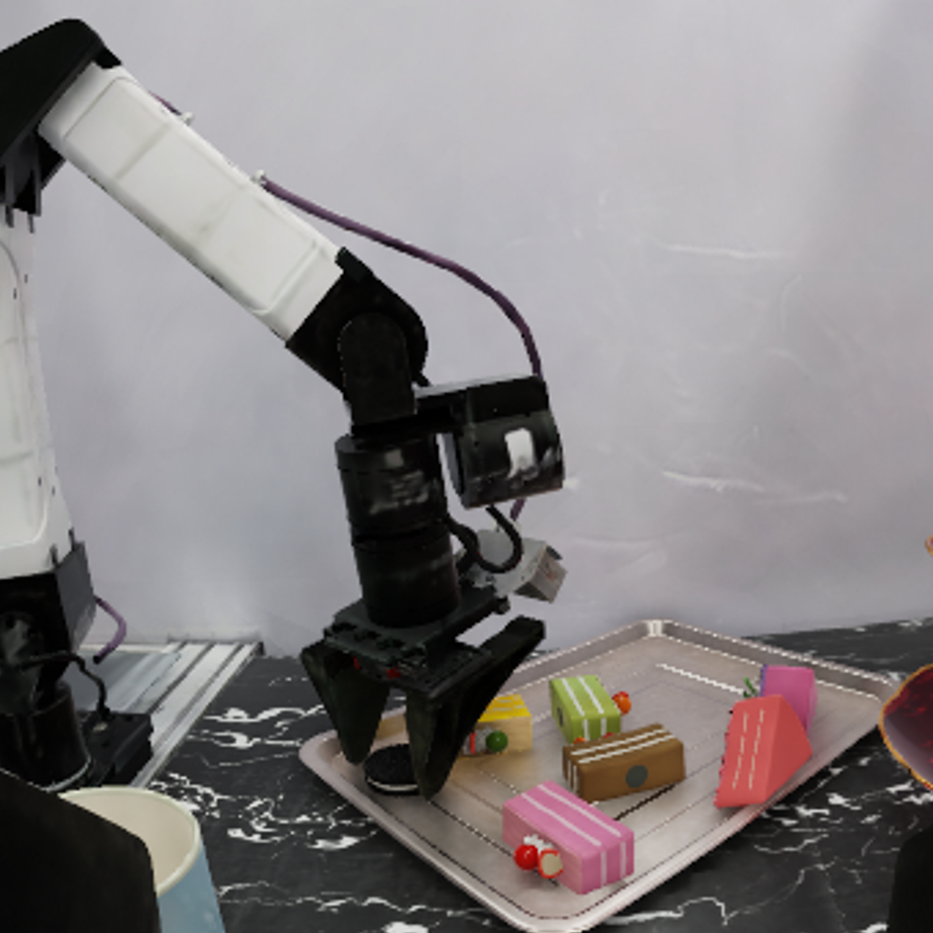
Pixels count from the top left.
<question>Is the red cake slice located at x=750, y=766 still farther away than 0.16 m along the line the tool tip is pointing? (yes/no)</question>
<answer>Yes</answer>
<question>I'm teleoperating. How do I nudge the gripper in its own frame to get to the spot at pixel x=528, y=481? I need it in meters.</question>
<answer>Left: 0.009 m, down: 0.045 m and forward: 0.409 m</answer>
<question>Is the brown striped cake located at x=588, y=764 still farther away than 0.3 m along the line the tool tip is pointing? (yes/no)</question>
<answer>Yes</answer>
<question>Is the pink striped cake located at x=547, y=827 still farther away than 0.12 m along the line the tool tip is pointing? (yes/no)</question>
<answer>Yes</answer>
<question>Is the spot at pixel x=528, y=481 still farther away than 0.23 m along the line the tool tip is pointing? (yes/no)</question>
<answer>Yes</answer>
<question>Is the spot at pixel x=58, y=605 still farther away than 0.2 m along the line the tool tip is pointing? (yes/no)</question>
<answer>Yes</answer>
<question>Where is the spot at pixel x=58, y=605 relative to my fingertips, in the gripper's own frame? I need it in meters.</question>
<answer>Left: 0.257 m, down: 0.100 m and forward: 0.329 m</answer>
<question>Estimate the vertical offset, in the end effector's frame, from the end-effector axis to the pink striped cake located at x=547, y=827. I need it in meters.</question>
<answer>Down: 0.201 m</answer>
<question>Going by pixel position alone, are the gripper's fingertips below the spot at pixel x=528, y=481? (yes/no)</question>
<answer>Yes</answer>
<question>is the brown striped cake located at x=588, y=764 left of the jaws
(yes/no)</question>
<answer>No</answer>
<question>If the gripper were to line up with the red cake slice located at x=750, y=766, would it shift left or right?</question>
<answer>Right</answer>
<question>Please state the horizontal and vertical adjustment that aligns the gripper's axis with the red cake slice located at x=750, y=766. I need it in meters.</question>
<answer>Right: 0.114 m and down: 0.197 m</answer>
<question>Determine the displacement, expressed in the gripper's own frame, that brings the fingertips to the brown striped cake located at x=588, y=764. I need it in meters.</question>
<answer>Right: 0.025 m, down: 0.202 m and forward: 0.377 m</answer>
